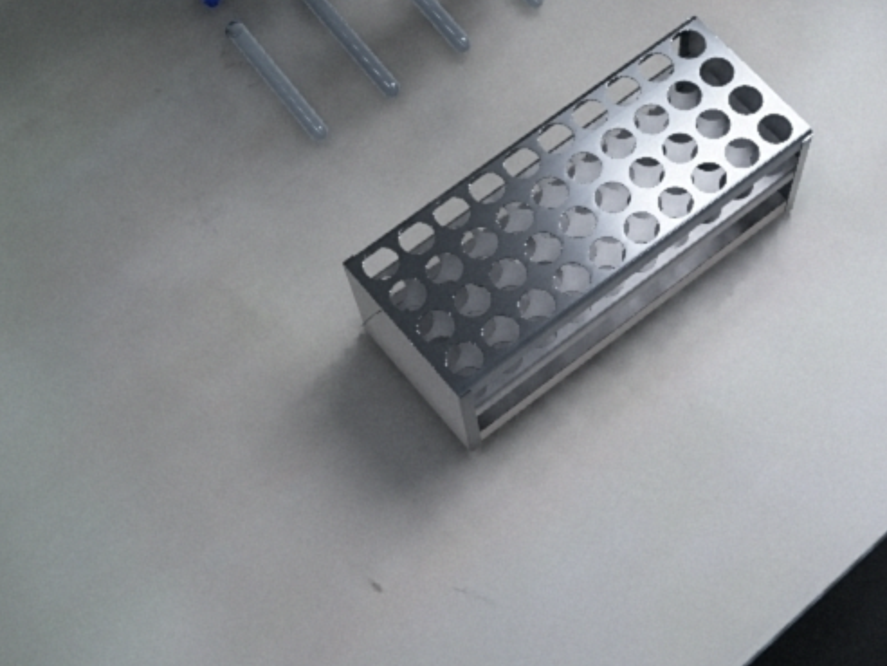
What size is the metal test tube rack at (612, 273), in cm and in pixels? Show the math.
Real span: about 28.7 cm
Edge pixels: (396, 365), (766, 84)
Span in pixels = sqrt((766 - 396)^2 + (365 - 84)^2) = 465 px
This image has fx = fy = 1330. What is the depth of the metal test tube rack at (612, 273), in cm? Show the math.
Distance = focal length * real span / span in pixels = 1330 * 28.7 / 465 = 82.1 cm
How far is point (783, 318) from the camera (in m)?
0.85
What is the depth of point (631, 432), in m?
0.83
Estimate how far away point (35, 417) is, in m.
0.83
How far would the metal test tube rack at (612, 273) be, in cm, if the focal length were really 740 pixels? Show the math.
Distance = focal length * real span / span in pixels = 740 * 28.7 / 465 = 45.7 cm
